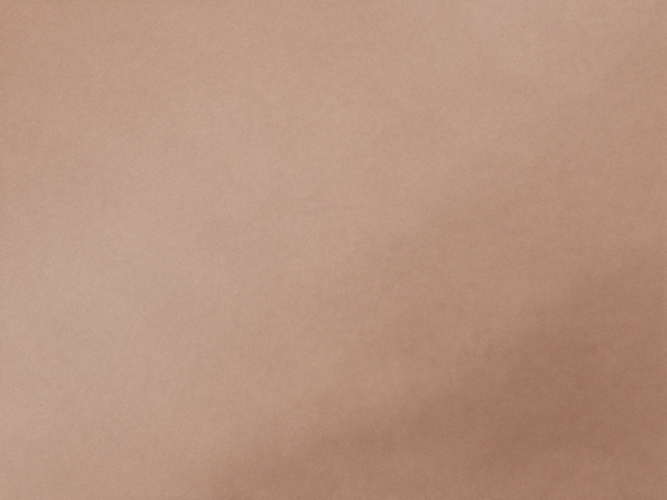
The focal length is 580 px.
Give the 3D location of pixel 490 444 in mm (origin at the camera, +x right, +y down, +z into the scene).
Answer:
(60, 74, 221)

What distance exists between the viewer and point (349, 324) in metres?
0.22

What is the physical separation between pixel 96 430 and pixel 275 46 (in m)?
0.16

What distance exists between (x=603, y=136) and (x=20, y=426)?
24.7 cm

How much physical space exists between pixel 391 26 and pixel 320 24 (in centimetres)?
2.7

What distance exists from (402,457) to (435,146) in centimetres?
11.9

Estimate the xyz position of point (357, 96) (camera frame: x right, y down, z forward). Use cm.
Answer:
(0.9, -5.9, 22.1)

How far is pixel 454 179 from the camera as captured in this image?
0.22 metres

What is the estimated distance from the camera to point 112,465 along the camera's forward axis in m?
0.22

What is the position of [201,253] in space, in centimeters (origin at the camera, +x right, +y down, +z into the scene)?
(-5.0, 0.1, 22.0)

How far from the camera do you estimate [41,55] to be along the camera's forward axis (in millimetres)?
220

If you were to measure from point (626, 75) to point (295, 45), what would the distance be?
0.13 meters

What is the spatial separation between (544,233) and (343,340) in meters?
0.09

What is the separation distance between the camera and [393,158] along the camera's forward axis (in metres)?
0.22

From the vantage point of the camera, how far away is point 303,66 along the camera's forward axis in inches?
8.71

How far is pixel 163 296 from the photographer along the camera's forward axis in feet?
0.72

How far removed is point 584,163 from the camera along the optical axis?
22.2cm

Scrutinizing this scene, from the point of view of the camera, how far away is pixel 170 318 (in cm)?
22.0
